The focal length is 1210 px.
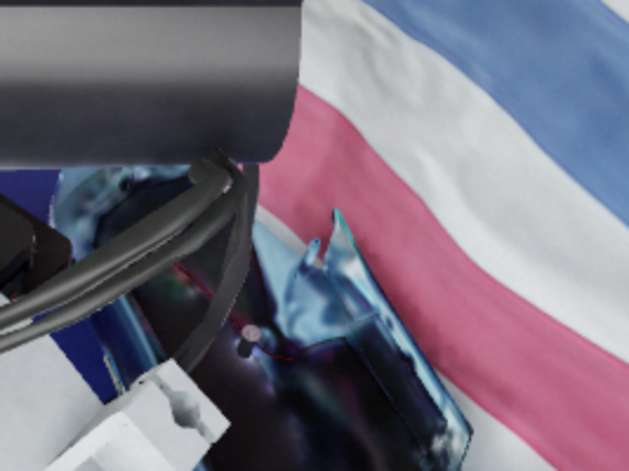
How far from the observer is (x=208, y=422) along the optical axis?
26.2cm

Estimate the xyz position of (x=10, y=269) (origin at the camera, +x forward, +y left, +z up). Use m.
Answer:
(0.298, 0.076, -0.009)

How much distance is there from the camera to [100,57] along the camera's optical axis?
0.691 feet

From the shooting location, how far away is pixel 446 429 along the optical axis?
49.2 cm

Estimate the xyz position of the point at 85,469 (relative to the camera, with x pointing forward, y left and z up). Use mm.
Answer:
(268, 50, -51)

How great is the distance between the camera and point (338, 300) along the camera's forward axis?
1.772ft

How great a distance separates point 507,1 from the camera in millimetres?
410

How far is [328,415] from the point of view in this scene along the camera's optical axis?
52.3 cm

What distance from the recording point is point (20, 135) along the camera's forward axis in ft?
0.709

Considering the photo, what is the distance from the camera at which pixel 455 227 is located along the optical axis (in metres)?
0.460

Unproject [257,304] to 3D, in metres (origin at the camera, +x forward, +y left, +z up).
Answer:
(0.548, 0.026, -0.031)

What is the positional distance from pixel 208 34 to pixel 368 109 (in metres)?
0.274

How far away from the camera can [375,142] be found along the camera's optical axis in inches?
19.21
